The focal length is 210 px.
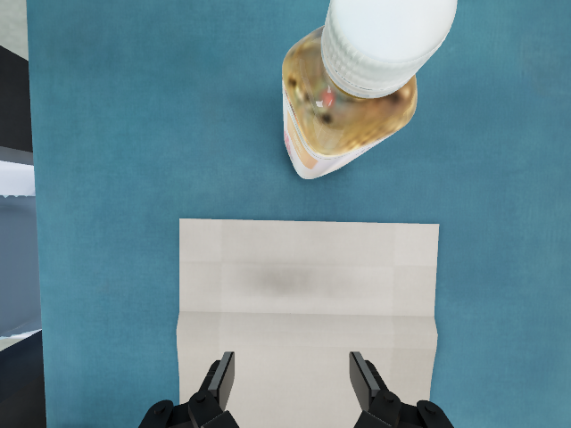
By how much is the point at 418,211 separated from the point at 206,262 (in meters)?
0.253

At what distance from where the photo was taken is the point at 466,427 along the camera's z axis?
25.8cm

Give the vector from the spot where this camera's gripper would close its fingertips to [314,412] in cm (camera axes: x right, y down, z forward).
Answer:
(3.0, 12.6, 9.1)

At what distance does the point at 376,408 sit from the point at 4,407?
518 millimetres

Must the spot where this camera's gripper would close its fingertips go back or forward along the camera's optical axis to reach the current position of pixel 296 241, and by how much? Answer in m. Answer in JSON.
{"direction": "forward", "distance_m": 0.081}

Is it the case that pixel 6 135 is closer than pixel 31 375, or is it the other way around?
pixel 6 135

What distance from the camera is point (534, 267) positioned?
24.9 centimetres

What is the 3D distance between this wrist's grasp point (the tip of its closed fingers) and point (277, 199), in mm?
153

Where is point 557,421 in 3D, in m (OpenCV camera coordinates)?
(0.331, 0.252, 0.258)

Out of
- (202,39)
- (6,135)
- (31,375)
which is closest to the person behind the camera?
(202,39)

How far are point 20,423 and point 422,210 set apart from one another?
0.649 m

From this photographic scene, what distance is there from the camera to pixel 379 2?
6.4 centimetres

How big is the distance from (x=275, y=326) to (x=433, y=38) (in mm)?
263

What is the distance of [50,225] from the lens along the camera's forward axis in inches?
9.69

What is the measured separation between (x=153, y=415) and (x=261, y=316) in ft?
0.490

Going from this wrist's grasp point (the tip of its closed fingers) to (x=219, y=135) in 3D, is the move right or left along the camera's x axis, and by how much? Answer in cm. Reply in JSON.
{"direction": "left", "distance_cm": 8.0}

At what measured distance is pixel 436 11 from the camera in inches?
2.53

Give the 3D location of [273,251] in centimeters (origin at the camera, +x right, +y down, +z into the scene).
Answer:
(-1.4, 4.3, 24.5)

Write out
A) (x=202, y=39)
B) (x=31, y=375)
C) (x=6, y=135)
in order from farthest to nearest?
1. (x=31, y=375)
2. (x=6, y=135)
3. (x=202, y=39)

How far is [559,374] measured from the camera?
0.256 meters

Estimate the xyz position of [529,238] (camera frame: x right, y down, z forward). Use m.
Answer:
(0.285, 0.029, 0.248)

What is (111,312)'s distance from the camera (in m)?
0.251

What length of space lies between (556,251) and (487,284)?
0.289 feet

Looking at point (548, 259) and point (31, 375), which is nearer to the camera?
point (548, 259)

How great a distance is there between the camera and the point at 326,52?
0.256 feet

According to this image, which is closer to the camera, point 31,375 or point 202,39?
point 202,39

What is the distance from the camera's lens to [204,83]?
23.9 cm
